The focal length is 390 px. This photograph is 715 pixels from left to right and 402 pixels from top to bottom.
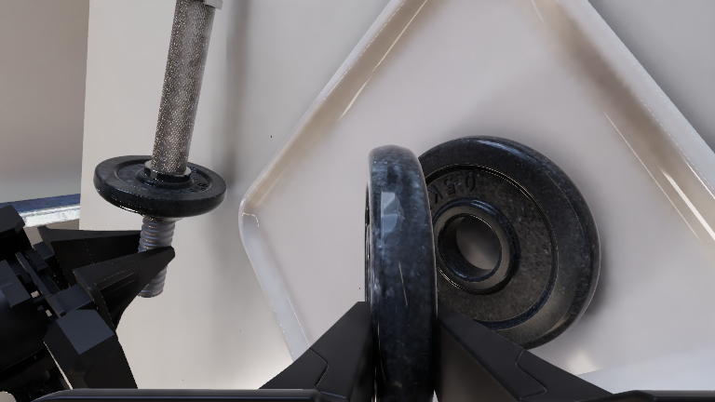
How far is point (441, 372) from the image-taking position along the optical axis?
3.49 inches

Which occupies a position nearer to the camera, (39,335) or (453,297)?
(453,297)

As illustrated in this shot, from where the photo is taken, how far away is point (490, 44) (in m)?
0.16

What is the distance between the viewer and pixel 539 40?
148 mm

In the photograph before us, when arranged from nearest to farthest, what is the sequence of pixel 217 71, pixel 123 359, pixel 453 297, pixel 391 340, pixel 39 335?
pixel 391 340, pixel 453 297, pixel 123 359, pixel 39 335, pixel 217 71

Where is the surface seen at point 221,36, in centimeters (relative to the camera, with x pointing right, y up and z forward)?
(-10.8, 13.0, 30.8)

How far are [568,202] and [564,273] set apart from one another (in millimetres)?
26

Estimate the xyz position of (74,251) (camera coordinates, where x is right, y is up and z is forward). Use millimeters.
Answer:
(-215, -38, 295)

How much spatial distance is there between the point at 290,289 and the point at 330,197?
89mm

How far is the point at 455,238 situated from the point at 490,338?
0.11 metres

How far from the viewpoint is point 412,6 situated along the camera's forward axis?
0.18m

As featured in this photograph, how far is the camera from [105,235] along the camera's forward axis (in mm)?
308

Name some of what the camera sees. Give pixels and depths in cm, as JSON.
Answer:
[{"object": "silver dumbbell bar", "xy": [171, 150], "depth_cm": 29.1}, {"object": "black plate", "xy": [412, 319], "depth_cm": 8.6}]

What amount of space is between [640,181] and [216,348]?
0.40 metres

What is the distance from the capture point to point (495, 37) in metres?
0.16

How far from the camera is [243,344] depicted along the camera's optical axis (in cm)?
36.4

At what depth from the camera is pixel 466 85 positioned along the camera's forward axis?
170 millimetres

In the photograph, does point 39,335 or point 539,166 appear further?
point 39,335
